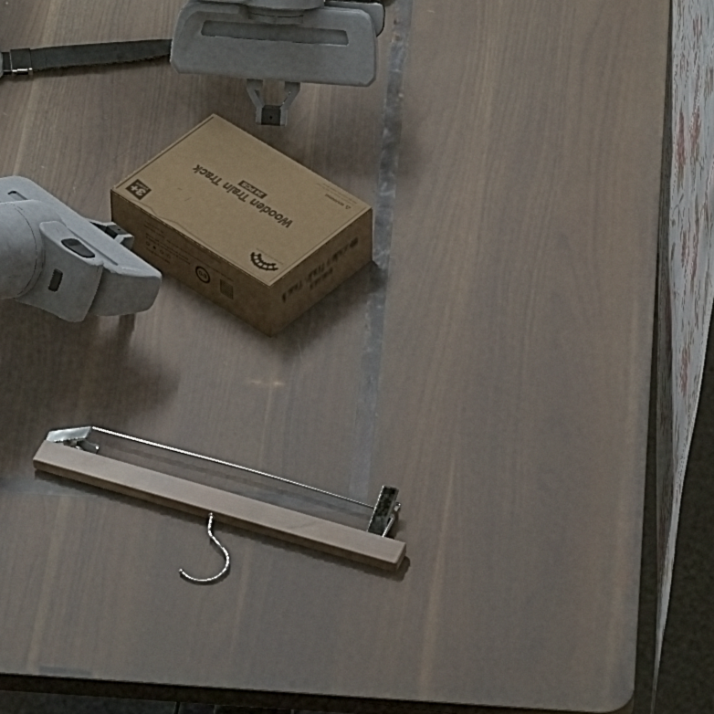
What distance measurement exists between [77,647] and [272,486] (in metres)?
0.26

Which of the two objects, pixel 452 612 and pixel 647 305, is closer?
pixel 452 612

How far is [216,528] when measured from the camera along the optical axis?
13.174ft

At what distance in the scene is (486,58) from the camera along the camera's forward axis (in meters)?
4.48

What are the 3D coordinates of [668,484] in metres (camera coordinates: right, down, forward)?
(0.294, 0.120, 4.205)

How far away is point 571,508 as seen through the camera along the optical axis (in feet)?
13.24

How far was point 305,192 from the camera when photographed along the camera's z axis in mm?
4237

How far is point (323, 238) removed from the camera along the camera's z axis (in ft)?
13.75

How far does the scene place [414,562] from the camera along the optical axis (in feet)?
13.08

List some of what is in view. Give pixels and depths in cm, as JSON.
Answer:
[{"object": "brown cardboard package", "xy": [310, 243], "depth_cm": 418.6}, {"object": "wooden hanger", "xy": [213, 503], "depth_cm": 401.6}, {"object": "dark belt", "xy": [37, 60], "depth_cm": 446.1}]

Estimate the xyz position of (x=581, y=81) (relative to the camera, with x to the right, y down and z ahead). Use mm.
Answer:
(224, -275, 4457)

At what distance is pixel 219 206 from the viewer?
13.851 feet

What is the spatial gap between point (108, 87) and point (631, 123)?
522 mm

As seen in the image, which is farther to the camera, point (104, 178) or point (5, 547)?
point (104, 178)

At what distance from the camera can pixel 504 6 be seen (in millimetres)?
4539

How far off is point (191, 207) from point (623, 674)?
659 millimetres

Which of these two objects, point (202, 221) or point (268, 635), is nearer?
point (268, 635)

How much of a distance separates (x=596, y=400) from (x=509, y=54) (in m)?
0.50
